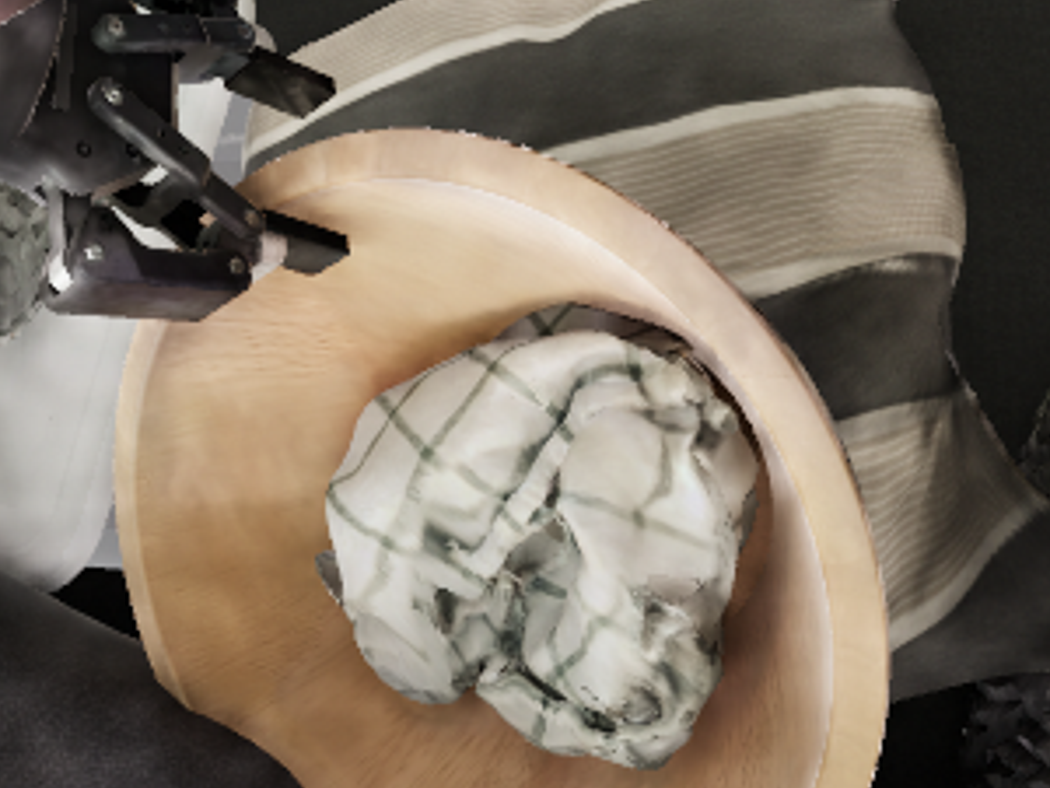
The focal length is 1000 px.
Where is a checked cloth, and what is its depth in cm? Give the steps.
Position in the image: (502, 523)
Opposite edges: (497, 714), (582, 305)
Size in the image = √((582 − 497)² + (714 − 305)²) = 418 px
Physical size ≈ 16.2 cm
Distance = focal length × physical size ÷ size in the image = 1000 × 16.2 ÷ 418 = 38.8 cm
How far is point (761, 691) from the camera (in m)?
0.320
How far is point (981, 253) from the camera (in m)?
0.485
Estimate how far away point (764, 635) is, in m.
0.340
